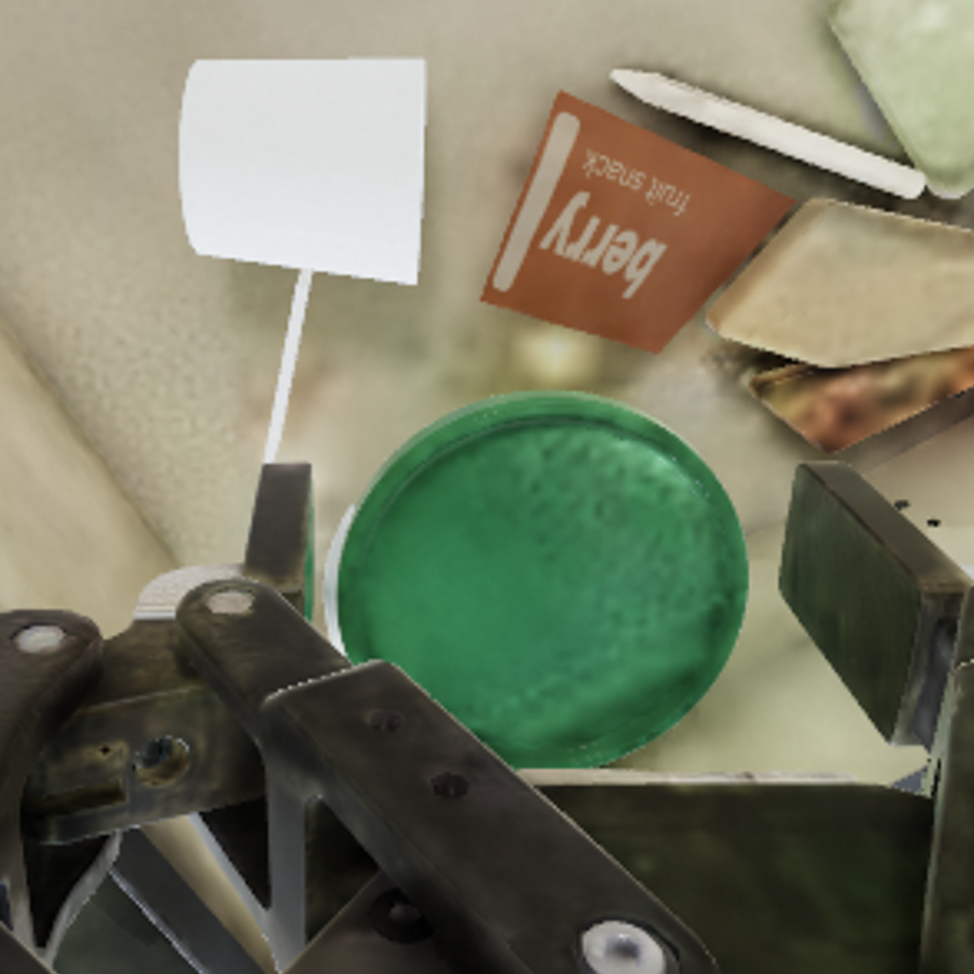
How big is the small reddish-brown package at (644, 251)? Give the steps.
Physical span ≈ 5.6 cm
Edges: (520, 194), (718, 285)
Span in pixels = √((718 - 520)² + (285 - 194)²) = 218 px
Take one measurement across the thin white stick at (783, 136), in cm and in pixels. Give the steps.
Physical span ≈ 8.1 cm
Edges: (610, 73), (922, 188)
Span in pixels = √((922 - 610)² + (188 - 73)²) = 333 px
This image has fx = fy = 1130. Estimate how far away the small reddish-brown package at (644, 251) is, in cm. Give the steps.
Distance from the camera = focal length · physical span / span in pixels = 1130 · 5.6 / 218 = 29.0 cm
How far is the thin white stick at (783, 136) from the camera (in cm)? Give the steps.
Distance from the camera = focal length · physical span / span in pixels = 1130 · 8.1 / 333 = 27.5 cm
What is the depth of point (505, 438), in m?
0.231
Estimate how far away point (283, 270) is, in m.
0.287
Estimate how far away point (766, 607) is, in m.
0.284
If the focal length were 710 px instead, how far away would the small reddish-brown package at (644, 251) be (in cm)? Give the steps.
Distance from the camera = focal length · physical span / span in pixels = 710 · 5.6 / 218 = 18.2 cm
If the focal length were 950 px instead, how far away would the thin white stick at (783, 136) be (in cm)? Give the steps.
Distance from the camera = focal length · physical span / span in pixels = 950 · 8.1 / 333 = 23.1 cm
